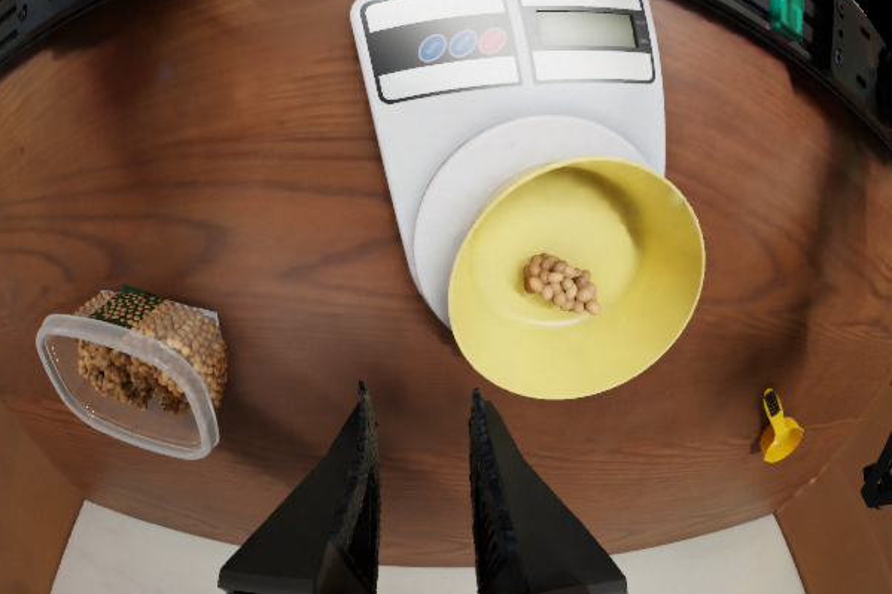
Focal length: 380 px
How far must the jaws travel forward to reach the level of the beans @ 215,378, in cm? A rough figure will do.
Approx. 9 cm

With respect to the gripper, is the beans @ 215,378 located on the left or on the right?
Left

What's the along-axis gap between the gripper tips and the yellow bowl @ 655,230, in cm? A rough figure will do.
Approx. 7 cm

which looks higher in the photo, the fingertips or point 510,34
Point 510,34

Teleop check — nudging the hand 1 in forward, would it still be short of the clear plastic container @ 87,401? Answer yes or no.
Yes

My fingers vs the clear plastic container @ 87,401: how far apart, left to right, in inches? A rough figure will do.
Left 11 in

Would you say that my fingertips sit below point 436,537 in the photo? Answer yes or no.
No

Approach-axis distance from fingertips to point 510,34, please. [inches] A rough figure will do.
Approx. 4 in

